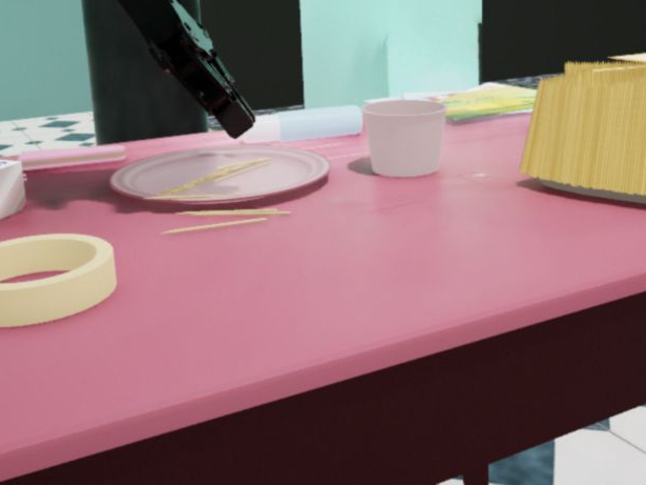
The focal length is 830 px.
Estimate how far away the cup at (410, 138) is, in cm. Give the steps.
Real size ≈ 5.5 cm
Opposite edges: (367, 138), (443, 138)
Apparent size = 443 - 367 = 76 px
Distance = focal length * real size / apparent size = 830 * 5.5 / 76 = 60.1 cm
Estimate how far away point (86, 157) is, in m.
0.66
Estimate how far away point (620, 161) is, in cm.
52.0
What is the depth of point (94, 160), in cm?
66.4
